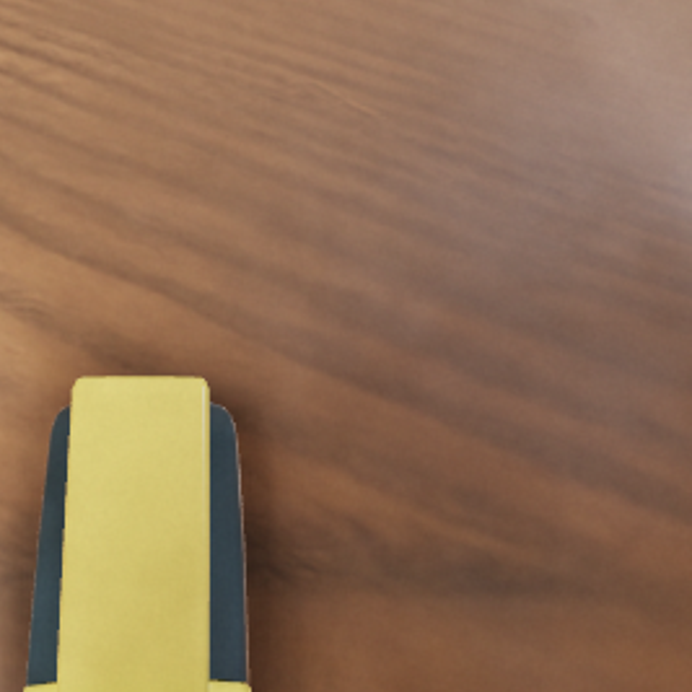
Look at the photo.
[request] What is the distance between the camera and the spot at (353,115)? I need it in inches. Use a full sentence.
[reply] The depth of the spot at (353,115) is 5.6 inches.
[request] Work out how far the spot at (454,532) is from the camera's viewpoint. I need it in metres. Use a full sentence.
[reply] The distance from the camera to the spot at (454,532) is 0.113 metres.
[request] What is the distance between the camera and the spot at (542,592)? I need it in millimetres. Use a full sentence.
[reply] The spot at (542,592) lies at roughly 111 millimetres from the camera.
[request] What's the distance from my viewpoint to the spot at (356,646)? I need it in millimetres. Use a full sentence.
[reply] The spot at (356,646) appears at a camera distance of 105 millimetres.
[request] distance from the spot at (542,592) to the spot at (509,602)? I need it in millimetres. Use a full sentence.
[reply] The direct distance between the spot at (542,592) and the spot at (509,602) works out to 4 millimetres.
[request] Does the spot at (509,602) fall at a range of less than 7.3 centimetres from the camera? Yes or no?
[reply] No.
